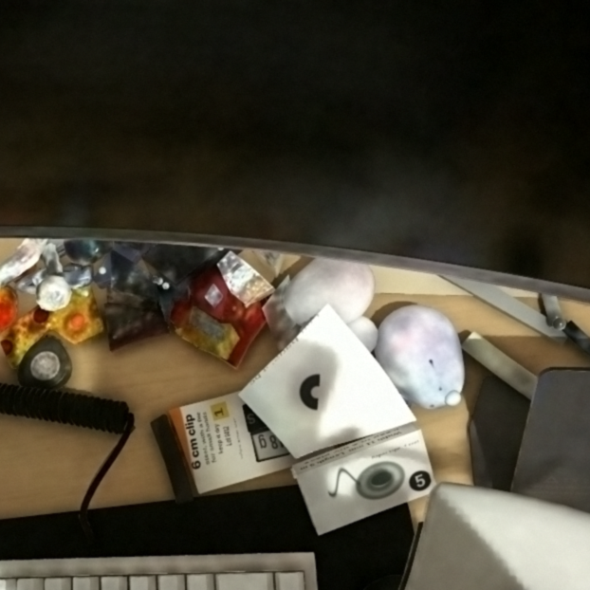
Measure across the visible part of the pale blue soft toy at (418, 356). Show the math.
True size: about 7.4 cm
Opposite edges: (409, 305), (429, 408)
Apparent size = sqrt((429 - 409)^2 + (408 - 305)^2) = 105 px
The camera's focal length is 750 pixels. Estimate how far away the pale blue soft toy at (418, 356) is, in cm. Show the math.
Distance = focal length * true size / apparent size = 750 * 7.4 / 105 = 52.9 cm
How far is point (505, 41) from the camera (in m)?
0.292
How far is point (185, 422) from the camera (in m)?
0.561
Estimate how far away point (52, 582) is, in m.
0.490
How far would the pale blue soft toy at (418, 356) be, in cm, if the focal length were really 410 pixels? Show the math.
Distance = focal length * true size / apparent size = 410 * 7.4 / 105 = 28.9 cm
